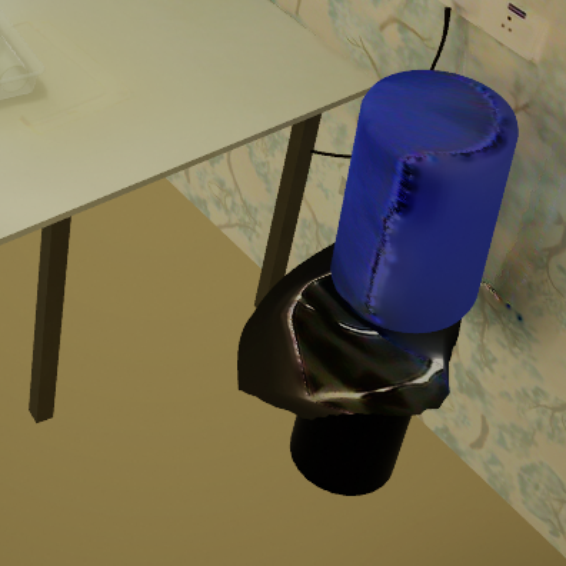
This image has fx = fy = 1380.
Q1. Could a parallel gripper set to 0.17 m close around the blue cylinder? Return JSON.
A1. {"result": false}

Q2. How long is the blue cylinder at its longest point (m)? Return JSON.
A2. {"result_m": 0.47}

Q3. Quick check: how far is the white wall socket at [465, 3] from the blue cylinder at [395, 243] (m)? Return JSON.
A3. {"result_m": 0.51}

